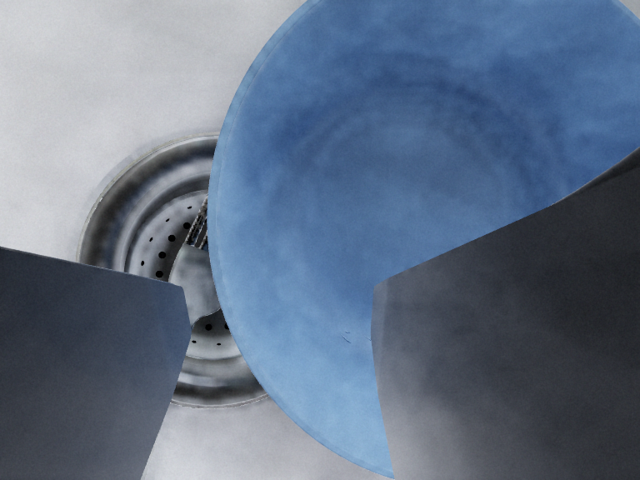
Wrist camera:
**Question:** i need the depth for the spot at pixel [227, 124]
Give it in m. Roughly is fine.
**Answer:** ~0.14 metres

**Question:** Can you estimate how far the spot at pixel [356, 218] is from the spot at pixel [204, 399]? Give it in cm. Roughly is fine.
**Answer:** ~10 centimetres

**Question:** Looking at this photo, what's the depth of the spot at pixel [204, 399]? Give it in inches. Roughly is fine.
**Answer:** ~8 inches

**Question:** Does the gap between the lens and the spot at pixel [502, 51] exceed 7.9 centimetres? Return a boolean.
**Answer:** true

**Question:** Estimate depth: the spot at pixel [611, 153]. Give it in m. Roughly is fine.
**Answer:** ~0.19 metres

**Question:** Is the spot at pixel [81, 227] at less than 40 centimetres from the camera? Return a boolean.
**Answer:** true

